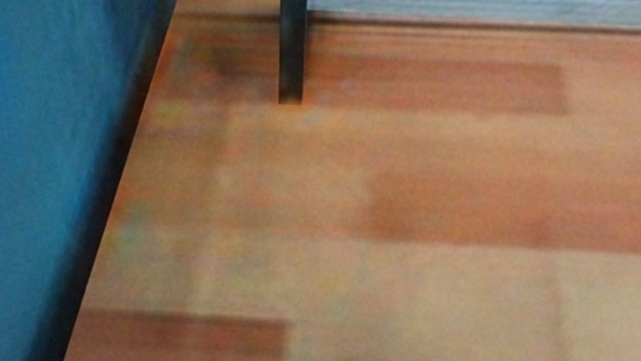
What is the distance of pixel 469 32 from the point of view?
0.956ft

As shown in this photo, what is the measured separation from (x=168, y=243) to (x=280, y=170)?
0.05 metres

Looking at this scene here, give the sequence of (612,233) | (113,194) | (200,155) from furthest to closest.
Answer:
(113,194) > (200,155) > (612,233)

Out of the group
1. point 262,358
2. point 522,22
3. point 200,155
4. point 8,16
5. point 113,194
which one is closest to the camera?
point 8,16

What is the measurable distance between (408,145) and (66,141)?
0.12 meters

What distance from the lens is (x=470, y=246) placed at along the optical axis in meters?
0.23

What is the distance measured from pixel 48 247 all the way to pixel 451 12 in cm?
18.6

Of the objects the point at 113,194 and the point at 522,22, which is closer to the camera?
the point at 113,194

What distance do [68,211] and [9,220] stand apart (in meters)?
0.04

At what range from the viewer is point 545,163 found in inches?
9.71

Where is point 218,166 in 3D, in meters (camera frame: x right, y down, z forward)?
(-0.036, -0.005, 0.246)

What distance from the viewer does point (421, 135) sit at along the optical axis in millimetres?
255

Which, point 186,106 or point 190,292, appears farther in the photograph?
point 186,106

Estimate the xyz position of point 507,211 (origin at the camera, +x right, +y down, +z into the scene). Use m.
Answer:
(0.063, 0.010, 0.234)

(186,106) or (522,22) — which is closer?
(186,106)

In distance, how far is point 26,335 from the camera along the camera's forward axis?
0.20 meters

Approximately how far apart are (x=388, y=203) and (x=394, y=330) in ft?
0.15

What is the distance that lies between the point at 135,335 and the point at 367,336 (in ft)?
0.23

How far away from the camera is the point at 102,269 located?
22.0cm

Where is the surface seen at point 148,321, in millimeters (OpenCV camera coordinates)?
(-52, 42, 209)

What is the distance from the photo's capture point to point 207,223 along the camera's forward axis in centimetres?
23.1

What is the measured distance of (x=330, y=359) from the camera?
0.660 feet

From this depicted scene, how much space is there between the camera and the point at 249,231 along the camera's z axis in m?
0.23
